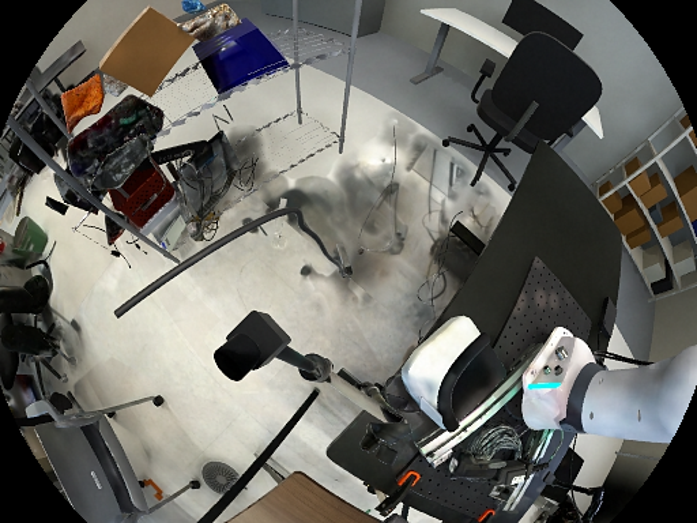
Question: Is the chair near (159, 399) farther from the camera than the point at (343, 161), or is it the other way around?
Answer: point at (343, 161)

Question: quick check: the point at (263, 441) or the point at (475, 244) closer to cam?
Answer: point at (263, 441)

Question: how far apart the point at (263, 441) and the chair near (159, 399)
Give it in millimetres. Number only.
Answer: 589

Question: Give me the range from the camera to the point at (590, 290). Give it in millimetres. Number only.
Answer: 525

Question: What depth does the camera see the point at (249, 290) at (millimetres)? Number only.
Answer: 1198

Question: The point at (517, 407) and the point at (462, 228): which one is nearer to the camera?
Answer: point at (517, 407)

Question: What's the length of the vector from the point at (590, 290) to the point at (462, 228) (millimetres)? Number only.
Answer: 873

